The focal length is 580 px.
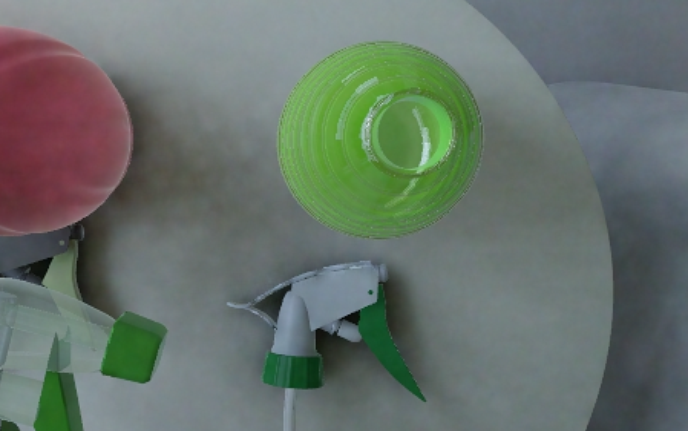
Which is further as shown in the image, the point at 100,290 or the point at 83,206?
the point at 100,290

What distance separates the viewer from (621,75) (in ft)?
2.409

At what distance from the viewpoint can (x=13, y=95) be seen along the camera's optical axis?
7.27 inches

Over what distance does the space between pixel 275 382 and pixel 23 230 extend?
0.137 metres

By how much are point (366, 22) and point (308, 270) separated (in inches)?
5.17

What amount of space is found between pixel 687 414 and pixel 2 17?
45.8 centimetres

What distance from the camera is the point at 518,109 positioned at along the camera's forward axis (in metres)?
0.312

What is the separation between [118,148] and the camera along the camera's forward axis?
0.811ft

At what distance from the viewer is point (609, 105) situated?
0.567m

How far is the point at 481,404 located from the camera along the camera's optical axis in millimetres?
329

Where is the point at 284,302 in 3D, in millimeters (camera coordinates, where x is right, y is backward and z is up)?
(-31, -298, -45)

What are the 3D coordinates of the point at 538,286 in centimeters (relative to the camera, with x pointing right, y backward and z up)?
(10.0, -32.4, -3.7)

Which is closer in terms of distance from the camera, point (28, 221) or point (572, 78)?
point (28, 221)

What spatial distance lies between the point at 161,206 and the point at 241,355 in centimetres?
9.1

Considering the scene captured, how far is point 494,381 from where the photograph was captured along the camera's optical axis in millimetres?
328

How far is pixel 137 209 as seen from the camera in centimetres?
29.7

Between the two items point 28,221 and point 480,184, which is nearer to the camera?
point 28,221
